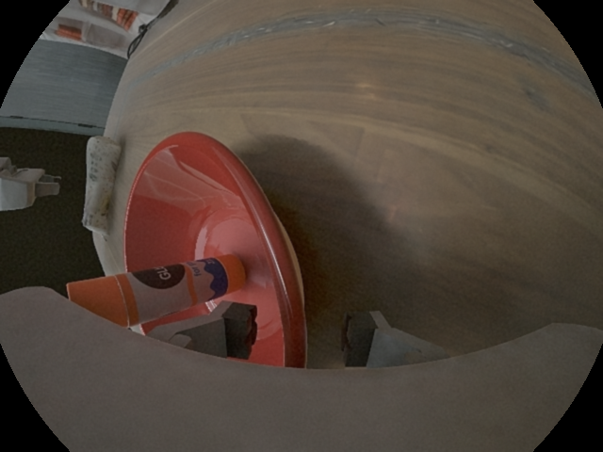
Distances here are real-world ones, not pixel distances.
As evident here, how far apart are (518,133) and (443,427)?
0.376 feet

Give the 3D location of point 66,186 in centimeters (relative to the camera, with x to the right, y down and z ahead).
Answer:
(-175.1, -29.1, 97.4)

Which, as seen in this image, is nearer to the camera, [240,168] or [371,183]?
[240,168]

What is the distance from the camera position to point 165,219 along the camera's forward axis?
144 mm

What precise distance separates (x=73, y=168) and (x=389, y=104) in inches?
78.48

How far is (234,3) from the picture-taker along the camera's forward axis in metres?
0.150

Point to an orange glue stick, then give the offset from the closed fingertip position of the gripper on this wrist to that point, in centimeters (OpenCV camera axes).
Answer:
(214, 282), offset (-4.8, -1.0, 2.6)

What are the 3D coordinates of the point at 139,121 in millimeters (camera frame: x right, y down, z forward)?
(-244, -157, 249)

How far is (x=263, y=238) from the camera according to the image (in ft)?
0.201

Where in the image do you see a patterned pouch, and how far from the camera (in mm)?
(98, 193), 288 mm

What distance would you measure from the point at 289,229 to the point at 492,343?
0.125 m

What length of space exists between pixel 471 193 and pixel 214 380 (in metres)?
0.108

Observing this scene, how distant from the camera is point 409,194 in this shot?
0.091 metres

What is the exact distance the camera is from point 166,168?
11.1cm

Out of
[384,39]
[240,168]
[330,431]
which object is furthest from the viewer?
[384,39]

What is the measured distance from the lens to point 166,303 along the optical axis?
0.087 m

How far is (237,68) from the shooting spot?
5.56 inches

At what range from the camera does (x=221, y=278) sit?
0.120 m

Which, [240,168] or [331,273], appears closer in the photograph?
[240,168]
